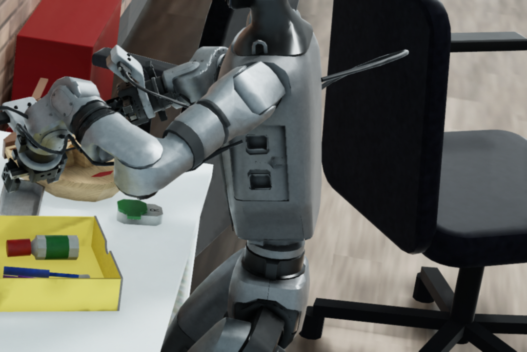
Q: Edge to edge, how wide is the bottle?
A: about 0.1 feet
Q: The bottle — how long is it?
A: about 0.2 feet
Q: distance camera the bottle
A: about 7.8 feet
